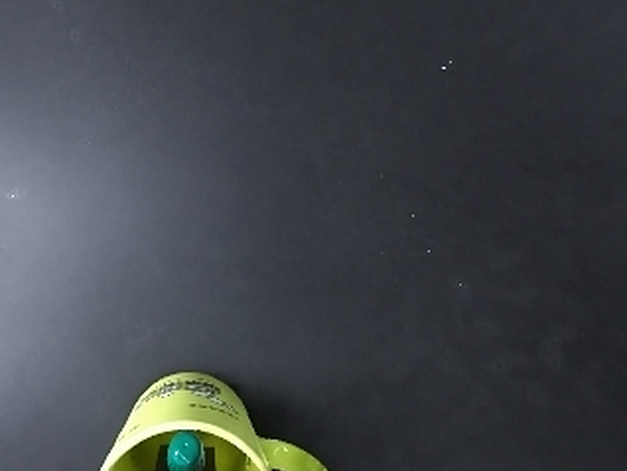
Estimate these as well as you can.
Where along the depth axis is point (227, 454), counting from the camera? Roughly 23.2cm.
Given 63cm, is point (620, 432) nearer the camera than that? Write 1 for yes and 0 for no. 1
Of point (202, 381) and point (133, 32), which lies nearer to the camera? Pretty sure it's point (202, 381).
Estimate how far point (620, 432) lies from point (484, 73) in the physical scene. roughly 27.2cm
I'd like the distance from the camera to point (381, 196). Around 30.1cm.
Which has more distance from the camera: point (239, 440) or point (484, 73)? Point (484, 73) sits farther back.
